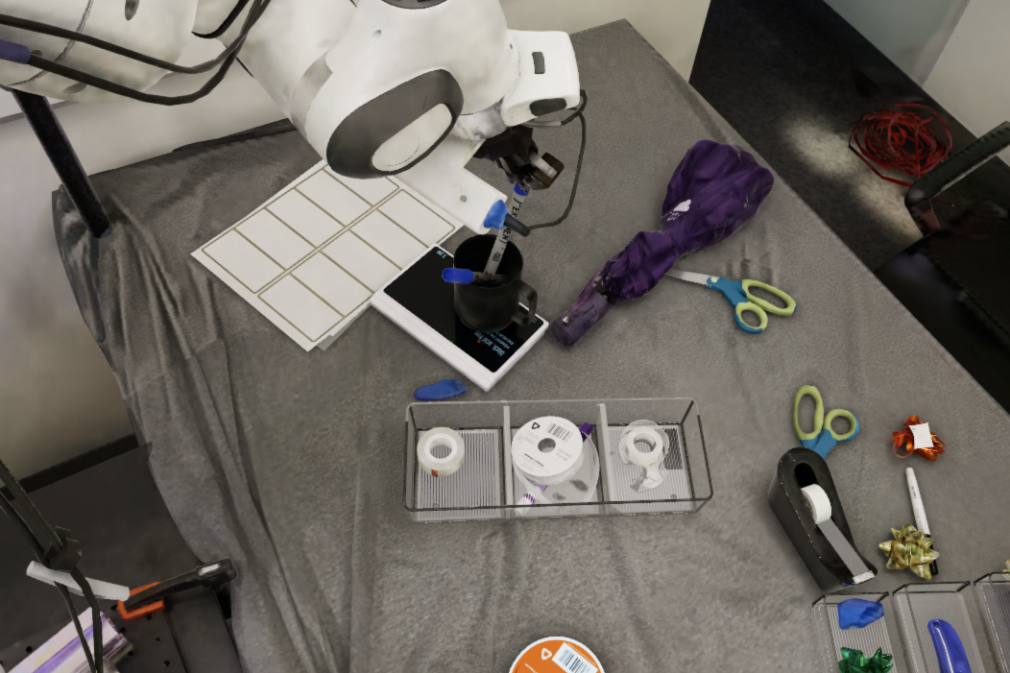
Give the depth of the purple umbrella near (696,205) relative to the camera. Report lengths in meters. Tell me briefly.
The depth of the purple umbrella near (696,205) is 1.170 meters.
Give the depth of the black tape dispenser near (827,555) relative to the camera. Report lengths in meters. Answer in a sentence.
The depth of the black tape dispenser near (827,555) is 0.932 meters.
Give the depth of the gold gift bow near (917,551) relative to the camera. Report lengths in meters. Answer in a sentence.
The depth of the gold gift bow near (917,551) is 0.970 meters.
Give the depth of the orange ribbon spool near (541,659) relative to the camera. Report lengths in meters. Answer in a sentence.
The depth of the orange ribbon spool near (541,659) is 0.852 meters.
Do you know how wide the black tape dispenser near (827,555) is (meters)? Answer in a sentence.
The physical width of the black tape dispenser near (827,555) comes out to 0.071 meters.
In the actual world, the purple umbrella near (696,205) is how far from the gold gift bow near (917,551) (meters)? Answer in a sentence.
Measured in 3D, the distance from the purple umbrella near (696,205) to the gold gift bow near (917,551) is 0.516 meters.
